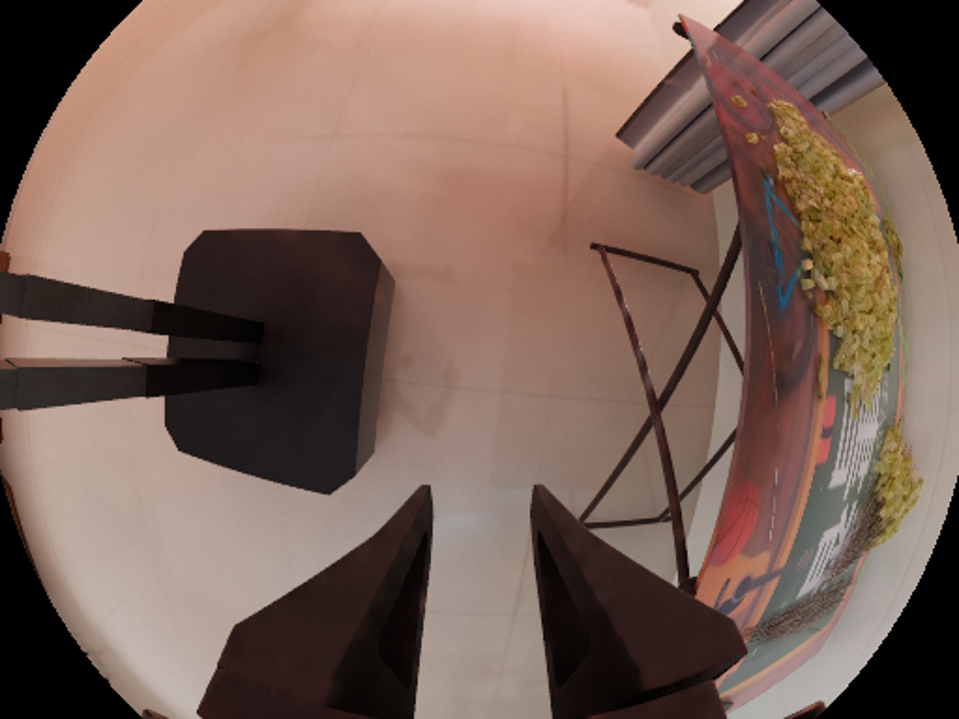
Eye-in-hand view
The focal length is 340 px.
- the surface at (763, 214) offset from gripper (L/R): Right 30.3 cm
- the surface at (725, 519) offset from gripper (L/R): Right 23.7 cm
- the surface at (742, 590) offset from gripper (L/R): Right 31.0 cm
- range to the surface at (742, 590): 24.7 cm
- end effector to the surface at (763, 214) axial: 20.9 cm
- the surface at (725, 519) ahead of fingertips along the gripper's axis: 8.6 cm
